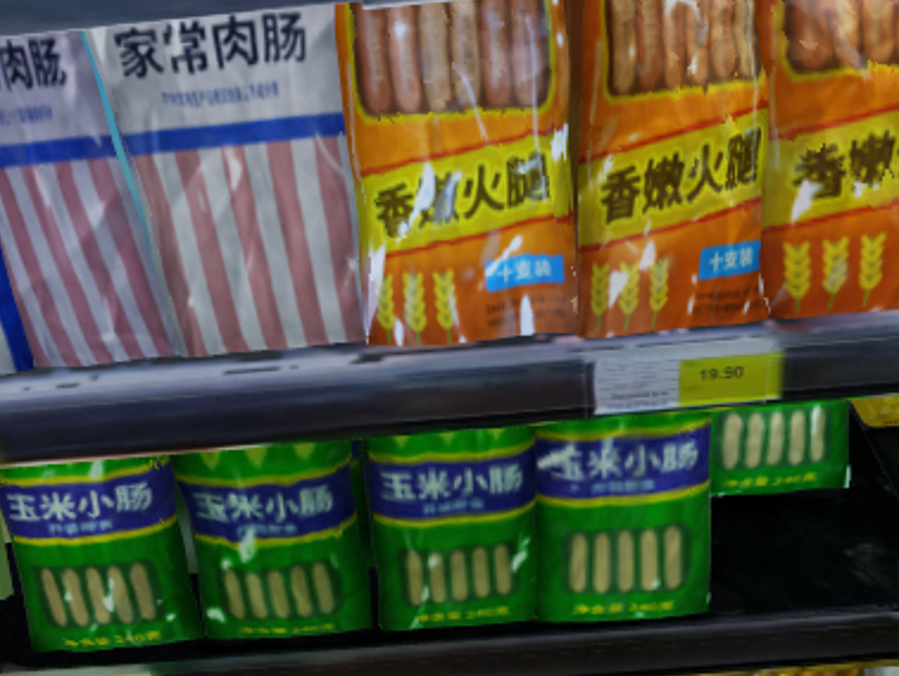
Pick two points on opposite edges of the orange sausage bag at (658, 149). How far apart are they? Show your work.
Physical size ≈ 9.3 cm
Edge pixels: (577, 149), (767, 149)
Size in pixels = 767 − 577 = 190 px
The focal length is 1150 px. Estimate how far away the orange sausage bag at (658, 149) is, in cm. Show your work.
Distance from the camera = focal length × physical size / size in pixels = 1150 × 9.3 / 190 = 56.3 cm
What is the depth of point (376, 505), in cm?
69.2
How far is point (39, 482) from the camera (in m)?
0.690
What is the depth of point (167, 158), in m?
0.588
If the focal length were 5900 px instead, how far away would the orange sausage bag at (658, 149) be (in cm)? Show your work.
Distance from the camera = focal length × physical size / size in pixels = 5900 × 9.3 / 190 = 288.8 cm
